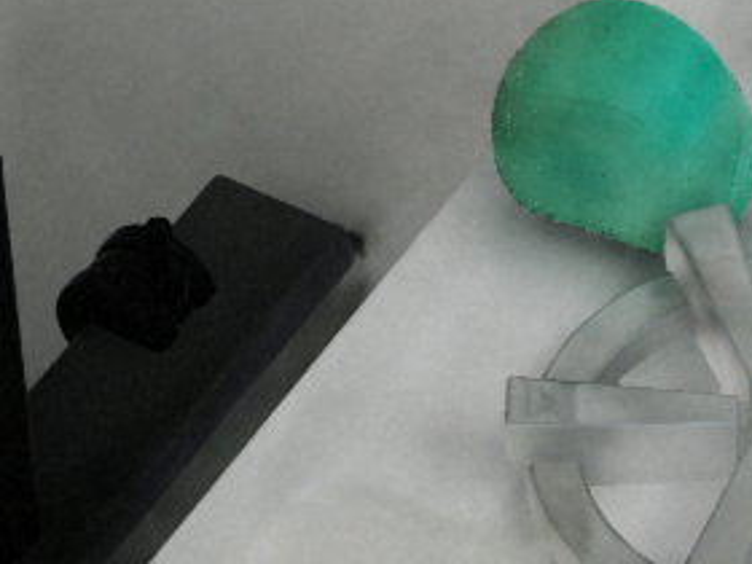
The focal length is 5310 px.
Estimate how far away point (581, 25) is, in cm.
141.6
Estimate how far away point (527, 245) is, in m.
1.427
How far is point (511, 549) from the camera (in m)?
1.352
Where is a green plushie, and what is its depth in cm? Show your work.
Pixel: (600, 111)
Edges: (592, 230), (671, 13)
Apparent span = √((671 − 592)² + (230 − 13)²) = 231 px
Physical span ≈ 6.1 cm
Depth = focal length × physical span / apparent span = 5310 × 6.1 / 231 = 140.2 cm
